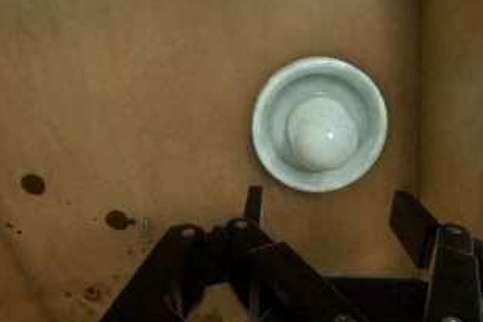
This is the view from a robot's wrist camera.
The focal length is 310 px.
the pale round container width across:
3.9 inches
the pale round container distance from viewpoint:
7.3 inches
